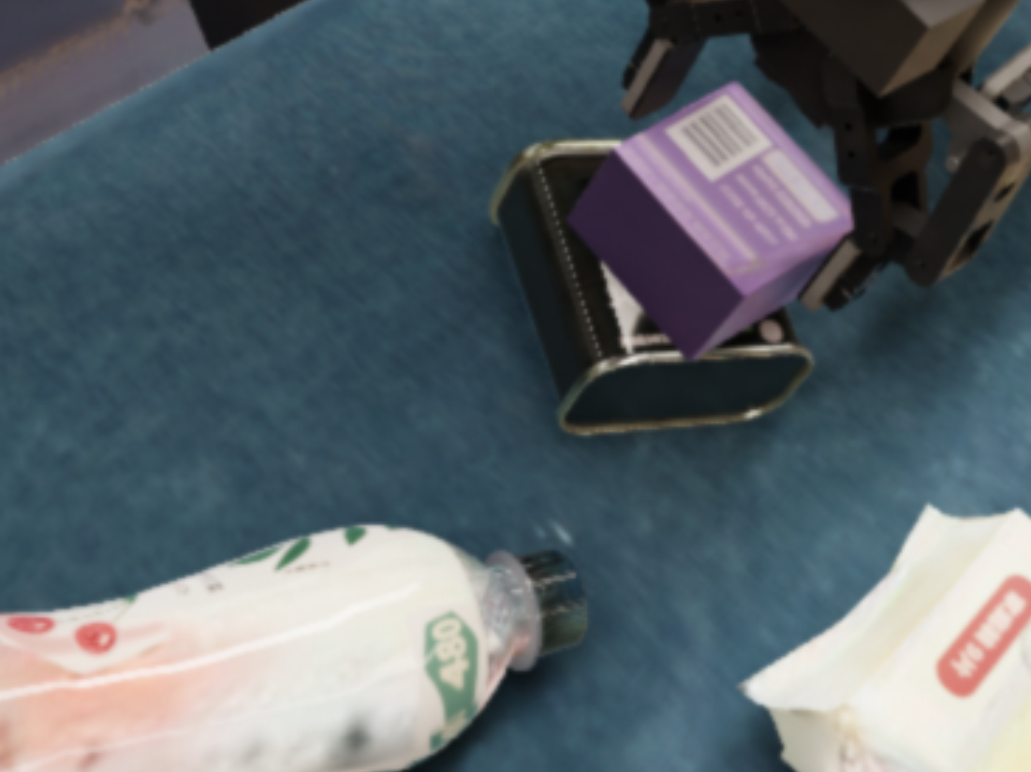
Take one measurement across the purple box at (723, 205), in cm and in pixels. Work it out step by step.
Physical span ≈ 7.9 cm
Edge pixels: (626, 289), (796, 143)
Span in pixels = √((796 − 626)² + (289 − 143)²) = 224 px
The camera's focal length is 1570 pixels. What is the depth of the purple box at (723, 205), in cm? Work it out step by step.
Depth = focal length × physical span / span in pixels = 1570 × 7.9 / 224 = 55.4 cm
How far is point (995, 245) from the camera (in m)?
0.700
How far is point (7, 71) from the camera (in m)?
0.768
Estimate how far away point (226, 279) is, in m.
0.548
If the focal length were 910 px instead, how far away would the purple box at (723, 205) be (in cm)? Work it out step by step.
Depth = focal length × physical span / span in pixels = 910 × 7.9 / 224 = 32.1 cm
